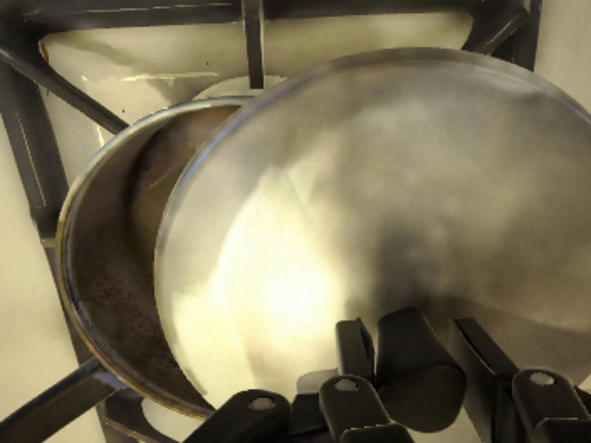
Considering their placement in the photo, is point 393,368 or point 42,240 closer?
point 393,368

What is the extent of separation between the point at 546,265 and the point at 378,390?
66mm

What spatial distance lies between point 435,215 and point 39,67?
0.190m

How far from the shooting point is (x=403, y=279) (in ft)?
0.538

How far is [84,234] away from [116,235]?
1.32 inches

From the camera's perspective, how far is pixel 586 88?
0.277m

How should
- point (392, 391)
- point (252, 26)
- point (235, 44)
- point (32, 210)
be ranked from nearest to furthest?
point (392, 391) → point (252, 26) → point (235, 44) → point (32, 210)

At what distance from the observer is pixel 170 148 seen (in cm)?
26.1

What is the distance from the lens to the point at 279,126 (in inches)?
6.00

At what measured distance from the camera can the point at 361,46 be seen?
282 mm

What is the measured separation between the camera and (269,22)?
26.7cm

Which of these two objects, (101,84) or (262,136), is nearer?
(262,136)

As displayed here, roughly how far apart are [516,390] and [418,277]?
0.051 m

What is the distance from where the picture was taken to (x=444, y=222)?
0.518 feet

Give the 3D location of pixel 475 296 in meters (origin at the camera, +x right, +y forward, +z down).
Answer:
(0.055, 0.168, 0.023)

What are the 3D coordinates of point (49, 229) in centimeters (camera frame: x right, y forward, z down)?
(-12.9, 29.2, 0.4)

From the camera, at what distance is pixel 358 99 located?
0.149 metres

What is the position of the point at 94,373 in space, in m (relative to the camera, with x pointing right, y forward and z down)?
(-0.093, 0.257, 0.071)

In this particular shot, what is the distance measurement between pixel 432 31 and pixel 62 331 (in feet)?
0.919

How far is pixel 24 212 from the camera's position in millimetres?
312

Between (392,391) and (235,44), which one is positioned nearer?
(392,391)

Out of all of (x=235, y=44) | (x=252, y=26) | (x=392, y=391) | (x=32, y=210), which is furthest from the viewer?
(x=32, y=210)
